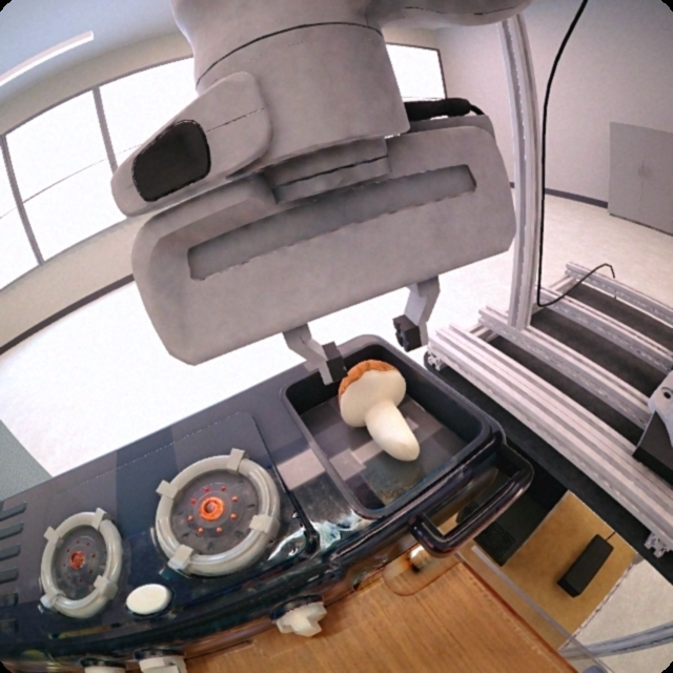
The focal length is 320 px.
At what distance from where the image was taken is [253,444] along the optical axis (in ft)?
0.662

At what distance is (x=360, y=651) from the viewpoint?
11.6 cm

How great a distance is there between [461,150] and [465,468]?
6.63 inches

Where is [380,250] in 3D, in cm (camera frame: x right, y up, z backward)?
(2.0, 4.0, -14.4)

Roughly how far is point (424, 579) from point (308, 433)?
121 mm

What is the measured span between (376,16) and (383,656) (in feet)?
0.997

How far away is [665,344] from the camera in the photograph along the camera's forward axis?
0.924 ft

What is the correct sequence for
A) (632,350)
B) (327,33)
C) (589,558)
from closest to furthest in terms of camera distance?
(327,33) < (632,350) < (589,558)

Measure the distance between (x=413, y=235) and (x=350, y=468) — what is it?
15.7 cm

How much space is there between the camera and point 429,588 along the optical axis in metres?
0.142

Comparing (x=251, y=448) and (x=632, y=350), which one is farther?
(x=632, y=350)

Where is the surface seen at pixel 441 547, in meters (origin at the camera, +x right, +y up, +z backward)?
(0.051, -0.104, -0.129)

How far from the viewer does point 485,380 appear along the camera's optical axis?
0.275 metres

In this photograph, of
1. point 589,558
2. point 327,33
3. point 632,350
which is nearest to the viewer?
point 327,33

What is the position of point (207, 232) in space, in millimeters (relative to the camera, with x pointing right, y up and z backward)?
(-53, 42, -120)

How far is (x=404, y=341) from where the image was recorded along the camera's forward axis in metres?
0.189

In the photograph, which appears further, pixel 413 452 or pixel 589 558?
pixel 589 558

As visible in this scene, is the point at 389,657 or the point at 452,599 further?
the point at 452,599

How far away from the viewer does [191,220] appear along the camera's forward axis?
0.359 ft

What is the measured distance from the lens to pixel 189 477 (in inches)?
6.95

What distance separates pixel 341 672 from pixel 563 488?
404 mm

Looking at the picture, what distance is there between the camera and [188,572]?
4.91 inches

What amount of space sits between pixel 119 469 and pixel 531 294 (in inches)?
16.24
